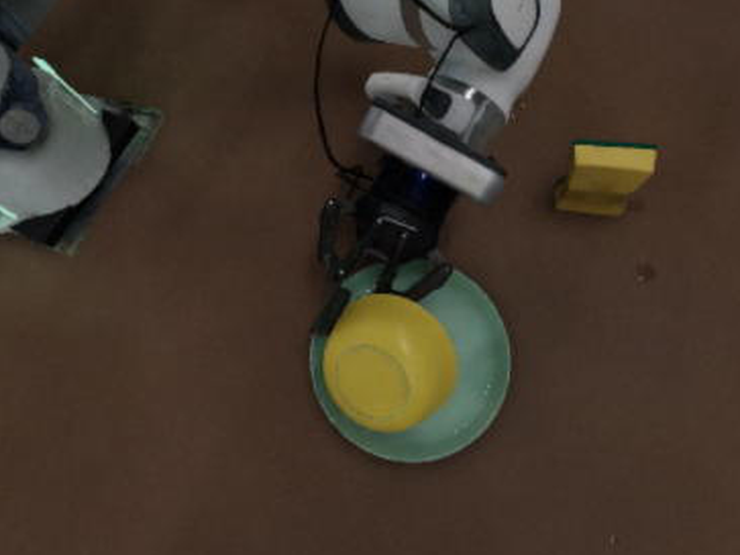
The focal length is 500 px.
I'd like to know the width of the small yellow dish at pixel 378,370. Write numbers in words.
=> Eleven centimetres.
